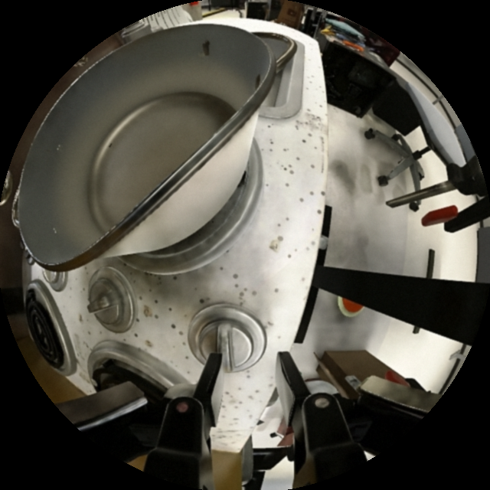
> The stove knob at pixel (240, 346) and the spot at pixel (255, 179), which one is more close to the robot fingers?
the stove knob at pixel (240, 346)
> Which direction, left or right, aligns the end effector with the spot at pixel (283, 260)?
right
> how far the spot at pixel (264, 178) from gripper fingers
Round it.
around 12 cm
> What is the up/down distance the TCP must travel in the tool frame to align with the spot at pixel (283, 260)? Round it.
up: 6 cm
